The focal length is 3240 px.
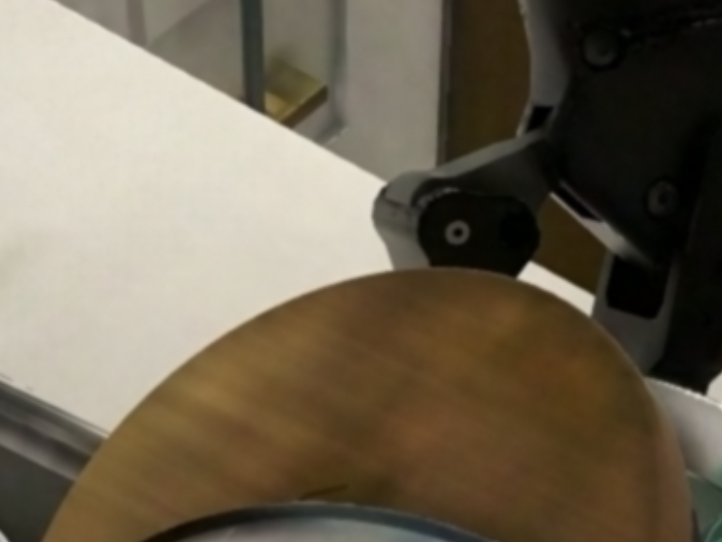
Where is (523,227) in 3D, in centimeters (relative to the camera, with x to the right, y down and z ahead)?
(2.7, -0.7, 53.8)

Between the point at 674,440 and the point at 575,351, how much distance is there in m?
0.018

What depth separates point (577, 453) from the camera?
1.356 feet

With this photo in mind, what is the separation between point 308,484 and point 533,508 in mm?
35

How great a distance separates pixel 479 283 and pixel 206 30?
86.1 cm

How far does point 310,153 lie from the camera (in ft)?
2.374

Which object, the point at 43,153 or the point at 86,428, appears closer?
the point at 86,428

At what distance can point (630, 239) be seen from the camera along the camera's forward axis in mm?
550

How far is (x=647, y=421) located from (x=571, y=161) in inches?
5.40

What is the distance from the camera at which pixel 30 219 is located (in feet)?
2.318

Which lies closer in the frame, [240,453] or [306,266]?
[240,453]

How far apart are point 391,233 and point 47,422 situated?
91 mm

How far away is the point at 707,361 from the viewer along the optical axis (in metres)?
0.547

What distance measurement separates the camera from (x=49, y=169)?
0.719 meters

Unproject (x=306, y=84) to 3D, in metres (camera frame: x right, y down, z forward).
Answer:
(-0.022, -0.076, 1.328)

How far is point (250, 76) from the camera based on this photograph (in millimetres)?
1229

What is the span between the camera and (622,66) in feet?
1.784

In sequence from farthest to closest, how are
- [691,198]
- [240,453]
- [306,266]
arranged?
[306,266], [691,198], [240,453]

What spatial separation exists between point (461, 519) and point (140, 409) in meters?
0.060

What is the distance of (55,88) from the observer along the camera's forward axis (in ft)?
2.424

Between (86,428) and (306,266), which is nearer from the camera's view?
(86,428)

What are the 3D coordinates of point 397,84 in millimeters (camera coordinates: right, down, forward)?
(16, -82, 1424)

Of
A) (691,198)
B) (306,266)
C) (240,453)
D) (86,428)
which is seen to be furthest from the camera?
(306,266)
